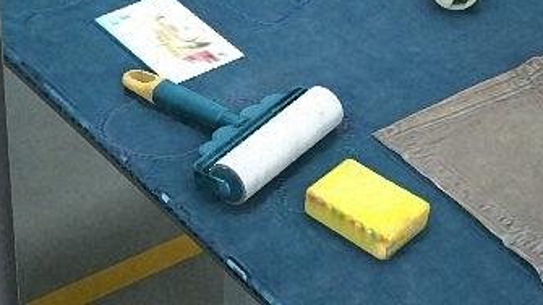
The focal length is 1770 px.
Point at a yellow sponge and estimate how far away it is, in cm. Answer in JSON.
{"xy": [346, 203], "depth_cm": 166.2}
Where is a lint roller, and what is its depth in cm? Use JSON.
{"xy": [282, 138], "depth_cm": 171.5}
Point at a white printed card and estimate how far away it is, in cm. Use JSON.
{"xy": [164, 51], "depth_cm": 189.2}
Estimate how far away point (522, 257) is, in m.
1.64
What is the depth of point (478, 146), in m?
1.77
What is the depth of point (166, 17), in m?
1.94
